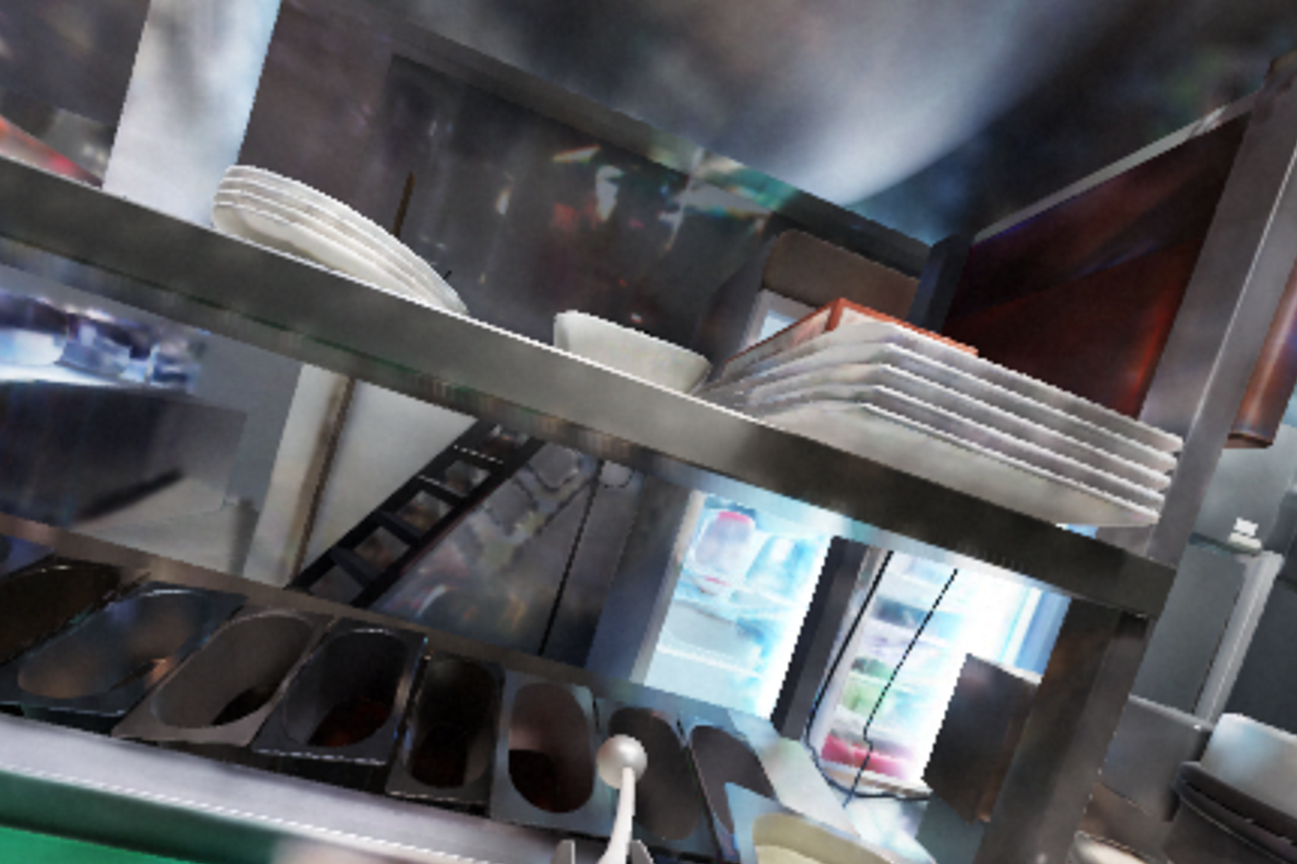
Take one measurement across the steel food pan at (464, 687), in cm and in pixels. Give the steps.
True size ≈ 9.5 cm
Opposite edges: (406, 721), (496, 741)
Size in the image = √((496 - 406)² + (741 - 721)²) = 92 px
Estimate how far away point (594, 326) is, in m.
0.364
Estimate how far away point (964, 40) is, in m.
0.358
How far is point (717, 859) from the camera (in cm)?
41.0
